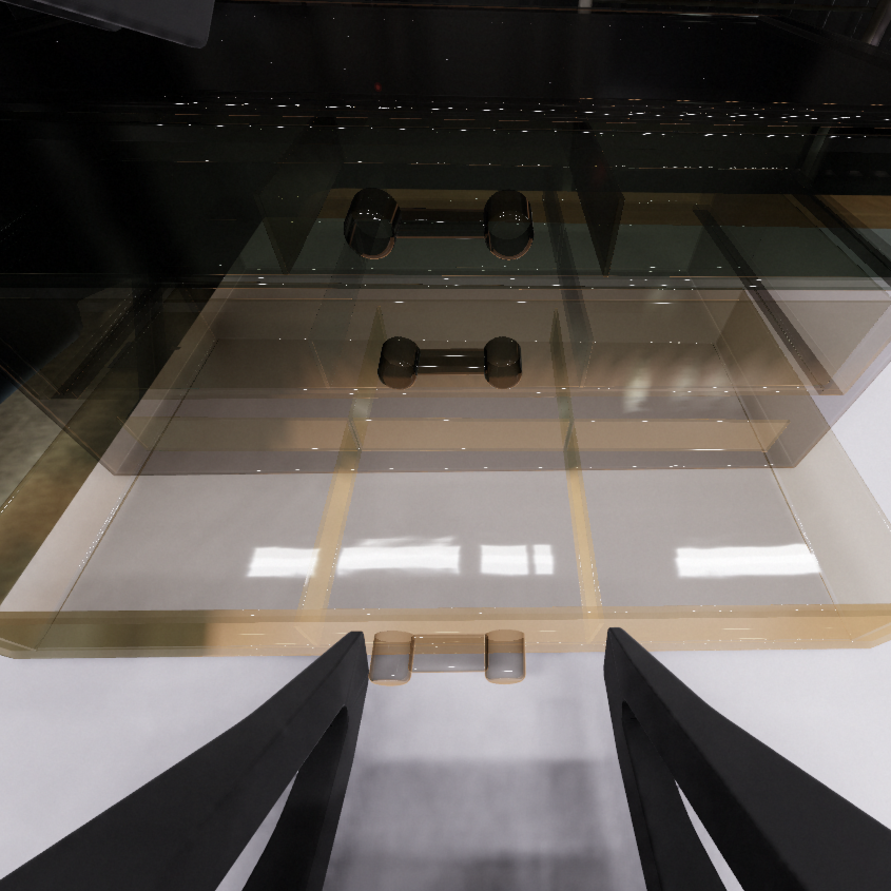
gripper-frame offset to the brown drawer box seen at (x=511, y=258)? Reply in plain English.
Measured from the fingertips in the tool frame, the brown drawer box seen at (x=511, y=258) lies 0.2 inches right, 3.3 inches up and 0.5 inches forward.

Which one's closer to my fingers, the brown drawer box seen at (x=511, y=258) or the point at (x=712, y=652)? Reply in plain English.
Checking the brown drawer box seen at (x=511, y=258) against the point at (x=712, y=652), the one nearer my gripper is the point at (x=712, y=652).

